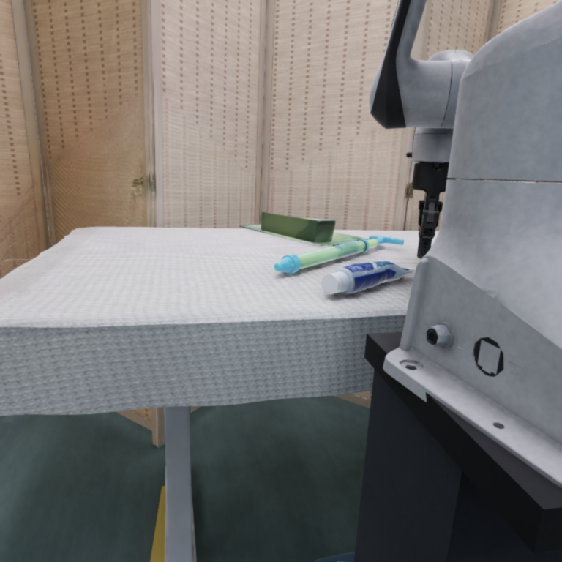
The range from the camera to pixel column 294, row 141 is 1.521 meters.
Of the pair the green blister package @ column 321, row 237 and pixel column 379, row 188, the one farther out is pixel column 379, row 188.
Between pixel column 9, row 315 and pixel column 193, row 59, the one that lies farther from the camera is pixel column 193, row 59.
